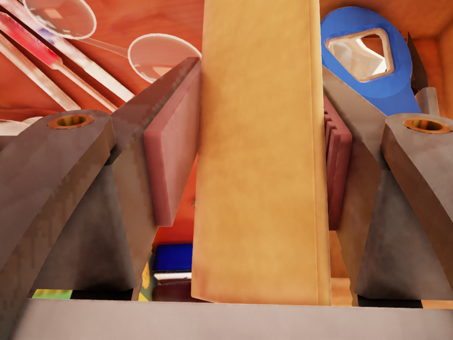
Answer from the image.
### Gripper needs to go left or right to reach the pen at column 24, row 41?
From what I can see, left.

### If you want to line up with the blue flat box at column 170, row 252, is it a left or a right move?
Left, judging by the image.

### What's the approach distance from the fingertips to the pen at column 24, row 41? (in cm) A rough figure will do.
I'd say 10 centimeters.

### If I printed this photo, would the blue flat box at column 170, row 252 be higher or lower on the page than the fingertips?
In the photo, the blue flat box at column 170, row 252 appears lower than the fingertips.

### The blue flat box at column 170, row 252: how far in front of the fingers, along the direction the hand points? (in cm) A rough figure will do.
That'd be 21 centimeters.

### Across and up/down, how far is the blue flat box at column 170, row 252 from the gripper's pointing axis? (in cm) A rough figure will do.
The alignment correction needed for the blue flat box at column 170, row 252 in the gripper's own frame is 10 centimeters left and 28 centimeters down.

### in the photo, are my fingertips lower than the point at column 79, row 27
Yes.

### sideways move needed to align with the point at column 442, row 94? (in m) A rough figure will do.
0.10 meters right to line up with the point at column 442, row 94.

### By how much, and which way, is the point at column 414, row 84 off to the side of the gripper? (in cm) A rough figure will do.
About 8 centimeters right, I think.

